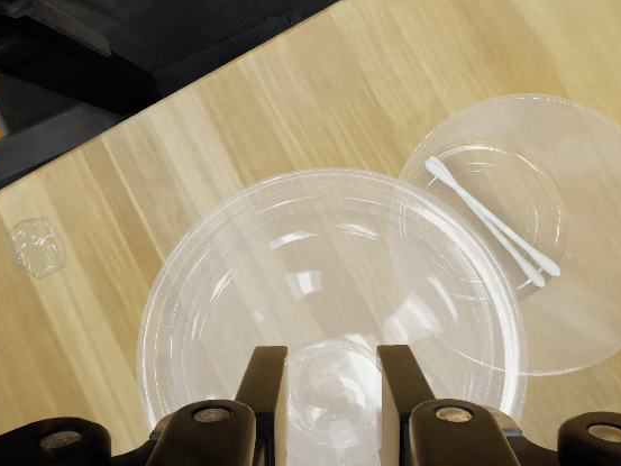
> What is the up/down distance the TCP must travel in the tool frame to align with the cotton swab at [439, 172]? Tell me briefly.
A correction of 4.8 cm up.
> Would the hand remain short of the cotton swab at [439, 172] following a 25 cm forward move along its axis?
nope
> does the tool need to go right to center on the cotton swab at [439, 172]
yep
